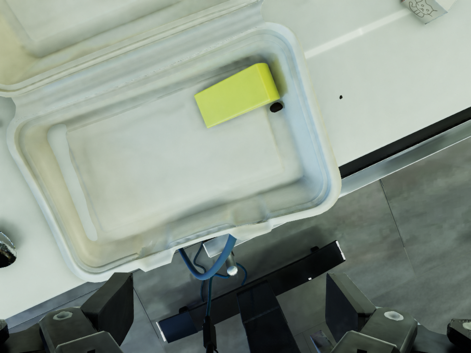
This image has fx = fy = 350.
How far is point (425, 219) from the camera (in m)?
1.272
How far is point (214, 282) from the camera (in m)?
1.215
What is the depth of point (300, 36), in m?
0.309
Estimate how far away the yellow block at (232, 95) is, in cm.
27.1
